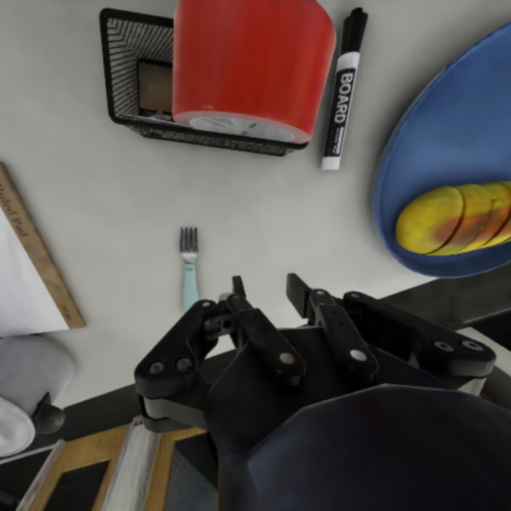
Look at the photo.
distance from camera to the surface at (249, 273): 26.4 centimeters
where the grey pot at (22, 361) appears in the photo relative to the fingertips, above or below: below
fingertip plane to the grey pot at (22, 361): 5.8 centimeters
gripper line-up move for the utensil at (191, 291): 7.7 centimeters to the left and 4.7 centimeters down
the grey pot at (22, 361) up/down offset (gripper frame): 13.1 centimeters down
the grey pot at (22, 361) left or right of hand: left
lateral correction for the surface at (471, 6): right
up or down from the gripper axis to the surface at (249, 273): down
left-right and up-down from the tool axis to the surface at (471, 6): 18.2 centimeters to the right and 23.1 centimeters up
